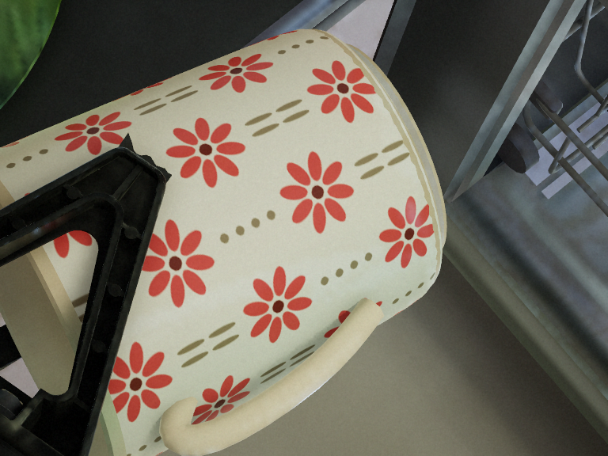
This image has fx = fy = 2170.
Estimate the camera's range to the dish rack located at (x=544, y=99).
131.9 cm

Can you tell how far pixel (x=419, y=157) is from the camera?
49.9 cm

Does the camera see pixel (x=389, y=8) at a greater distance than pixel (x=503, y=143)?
No

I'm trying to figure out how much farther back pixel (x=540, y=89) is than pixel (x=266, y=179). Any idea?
83.5 cm

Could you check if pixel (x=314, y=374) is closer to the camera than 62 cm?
Yes

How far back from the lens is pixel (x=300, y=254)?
48.7 cm

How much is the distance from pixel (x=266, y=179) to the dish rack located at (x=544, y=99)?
85.1 cm

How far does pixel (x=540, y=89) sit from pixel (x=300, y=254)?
85.1 cm

